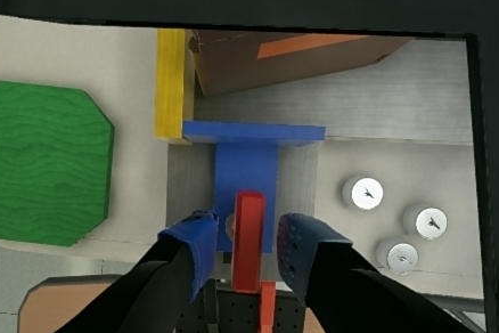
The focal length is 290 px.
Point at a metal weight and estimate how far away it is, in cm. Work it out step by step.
Location: (363, 191)
Edge pixels: (363, 176), (363, 209)
Apparent size = 209 - 176 = 33 px
Actual size ≈ 2.4 cm
Distance = focal length · actual size / apparent size = 290 · 2.4 / 33 = 21.1 cm
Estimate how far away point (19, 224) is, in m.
0.224
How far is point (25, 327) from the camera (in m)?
0.450
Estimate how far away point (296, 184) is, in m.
0.167
